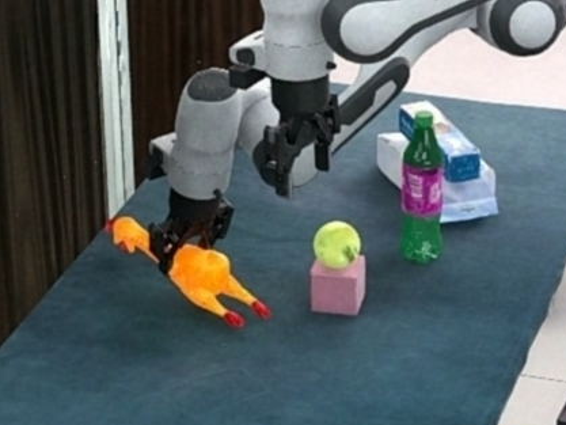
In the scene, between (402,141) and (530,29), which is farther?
(402,141)

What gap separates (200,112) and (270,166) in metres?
0.277

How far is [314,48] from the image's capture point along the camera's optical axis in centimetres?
249.3

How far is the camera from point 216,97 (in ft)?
9.133

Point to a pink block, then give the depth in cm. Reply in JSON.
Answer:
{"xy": [341, 299], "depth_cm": 295.2}

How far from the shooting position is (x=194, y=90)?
9.174ft

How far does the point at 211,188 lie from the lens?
9.422ft

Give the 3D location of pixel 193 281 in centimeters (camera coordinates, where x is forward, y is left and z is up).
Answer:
(295.2, 13.1, -10.1)

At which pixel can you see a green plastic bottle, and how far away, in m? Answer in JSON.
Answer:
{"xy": [417, 201], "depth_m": 3.049}

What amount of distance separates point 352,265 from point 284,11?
1.943 feet

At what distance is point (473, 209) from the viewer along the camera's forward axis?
3.235m

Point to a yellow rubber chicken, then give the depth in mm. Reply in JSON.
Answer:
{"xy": [201, 269], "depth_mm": 2937}

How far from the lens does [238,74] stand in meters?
2.548

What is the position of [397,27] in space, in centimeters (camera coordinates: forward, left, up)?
(238.4, -13.4, 21.7)

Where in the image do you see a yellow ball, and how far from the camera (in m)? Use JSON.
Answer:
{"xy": [340, 250], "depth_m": 2.911}

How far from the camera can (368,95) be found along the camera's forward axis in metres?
2.816

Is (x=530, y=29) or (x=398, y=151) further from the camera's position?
(x=398, y=151)

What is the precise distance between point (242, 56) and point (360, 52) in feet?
0.690

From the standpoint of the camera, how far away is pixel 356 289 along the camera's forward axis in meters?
2.938

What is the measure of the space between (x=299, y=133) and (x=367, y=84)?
28.5 cm
